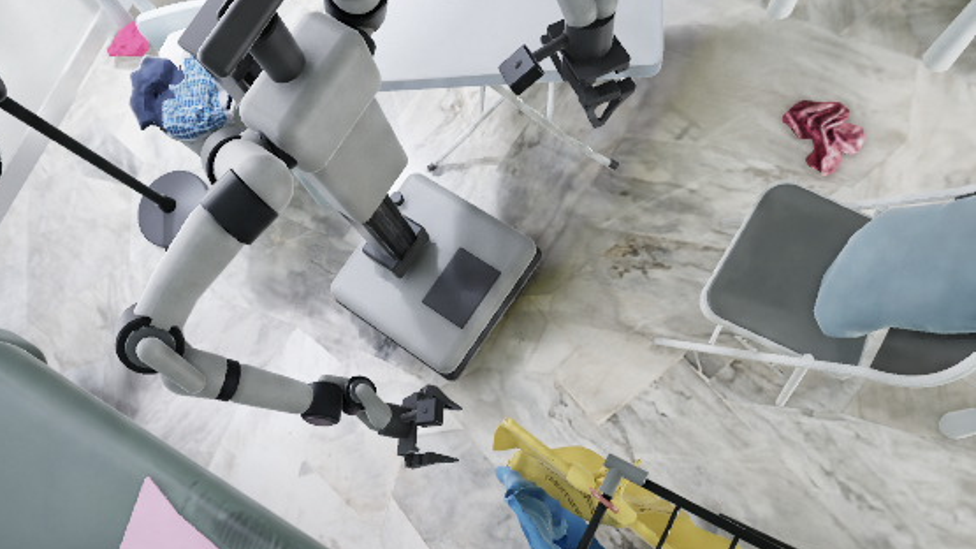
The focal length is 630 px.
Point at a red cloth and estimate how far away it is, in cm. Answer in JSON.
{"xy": [815, 125], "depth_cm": 185.3}
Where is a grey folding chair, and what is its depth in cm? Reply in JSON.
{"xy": [762, 273], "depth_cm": 143.3}
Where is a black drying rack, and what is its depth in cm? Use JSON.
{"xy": [623, 467], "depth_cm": 102.8}
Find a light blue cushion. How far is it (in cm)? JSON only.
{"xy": [892, 266], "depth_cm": 119.2}
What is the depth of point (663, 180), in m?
1.952
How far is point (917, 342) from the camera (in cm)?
113.7
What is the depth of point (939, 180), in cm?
176.8
